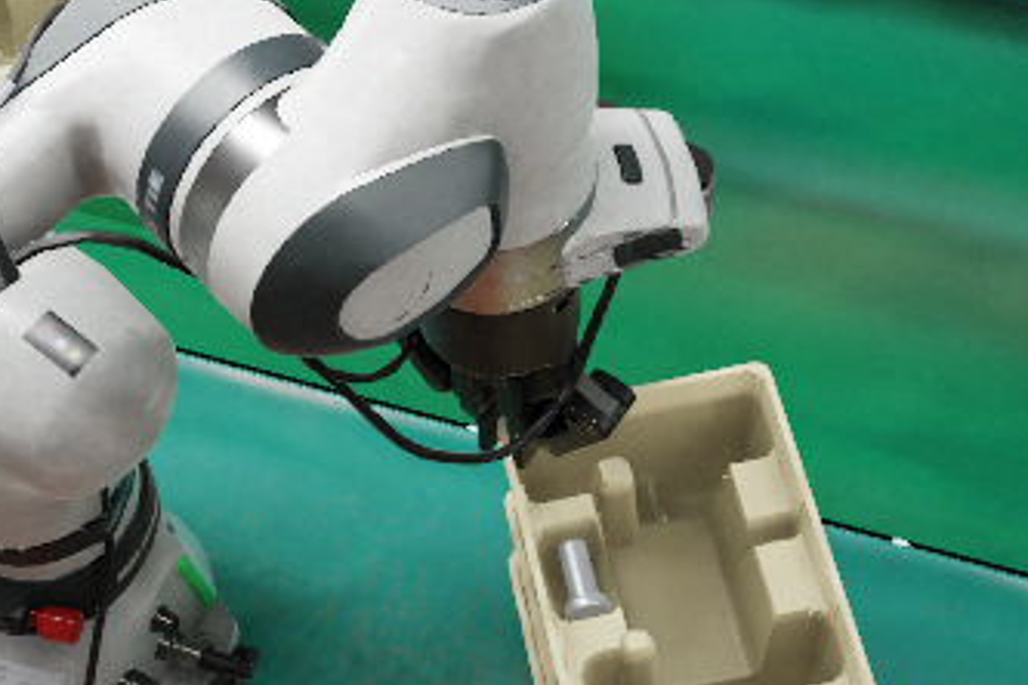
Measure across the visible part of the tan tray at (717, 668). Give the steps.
Actual span ≈ 14.1 cm
Opposite edges: (552, 657), (833, 563)
Span in the image = √((833 - 552)² + (657 - 563)²) = 296 px
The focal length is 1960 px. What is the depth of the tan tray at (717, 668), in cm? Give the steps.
Distance = focal length · actual span / span in the image = 1960 · 14.1 / 296 = 93.4 cm
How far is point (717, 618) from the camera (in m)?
1.00
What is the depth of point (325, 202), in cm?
68.1
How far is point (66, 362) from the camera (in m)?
0.85
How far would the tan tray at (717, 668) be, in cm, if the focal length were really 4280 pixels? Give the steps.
Distance = focal length · actual span / span in the image = 4280 · 14.1 / 296 = 203.9 cm
